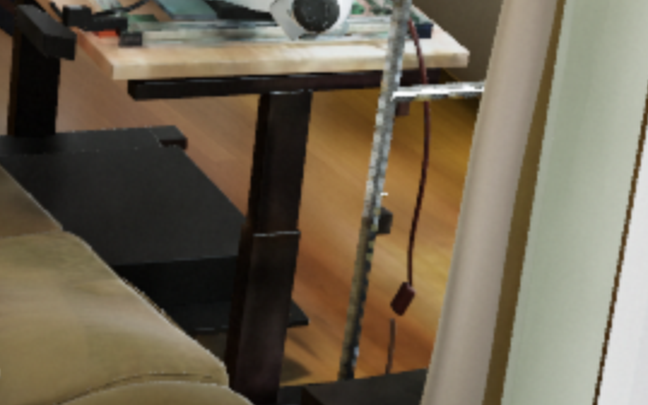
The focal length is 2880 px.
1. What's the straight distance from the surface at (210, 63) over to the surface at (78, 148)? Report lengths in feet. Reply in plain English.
Around 4.1 feet.
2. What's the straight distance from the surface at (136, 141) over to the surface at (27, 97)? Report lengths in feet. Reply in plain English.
Around 0.8 feet.
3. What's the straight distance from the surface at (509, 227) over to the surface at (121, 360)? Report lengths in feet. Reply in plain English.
Around 3.8 feet.
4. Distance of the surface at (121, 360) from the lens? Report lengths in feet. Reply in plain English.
Its depth is about 13.1 feet.
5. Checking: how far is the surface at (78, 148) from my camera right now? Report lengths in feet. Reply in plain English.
Its depth is about 18.3 feet.
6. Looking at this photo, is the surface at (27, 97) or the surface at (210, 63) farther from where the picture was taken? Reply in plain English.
The surface at (27, 97) sits farther back.
